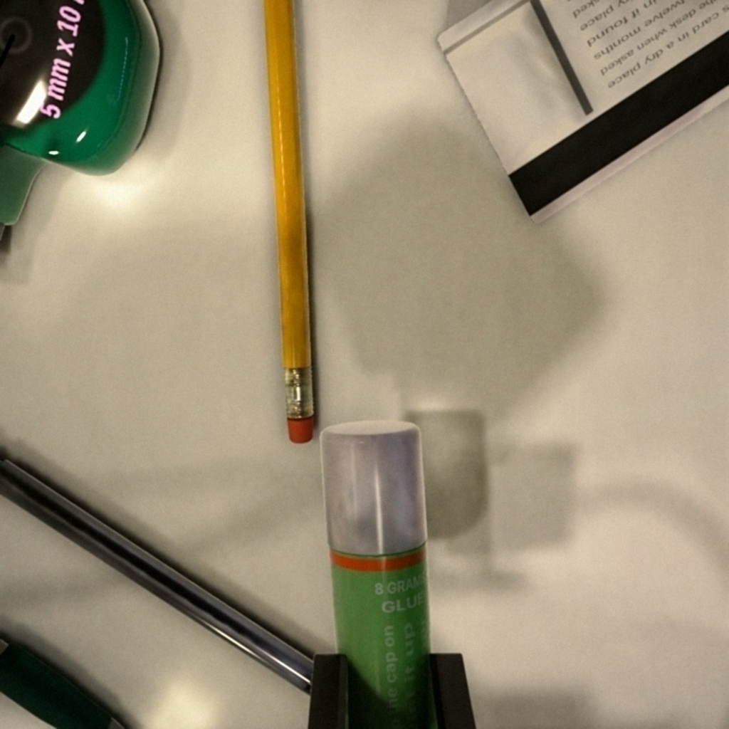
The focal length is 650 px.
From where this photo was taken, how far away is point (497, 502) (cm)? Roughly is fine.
around 18 centimetres
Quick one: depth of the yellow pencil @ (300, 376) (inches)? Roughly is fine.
around 7 inches
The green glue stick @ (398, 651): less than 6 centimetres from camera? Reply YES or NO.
NO
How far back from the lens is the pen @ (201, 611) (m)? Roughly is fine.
around 0.18 metres
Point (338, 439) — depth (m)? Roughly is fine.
around 0.12 metres
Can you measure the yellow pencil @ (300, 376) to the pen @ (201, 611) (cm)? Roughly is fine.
around 7 centimetres
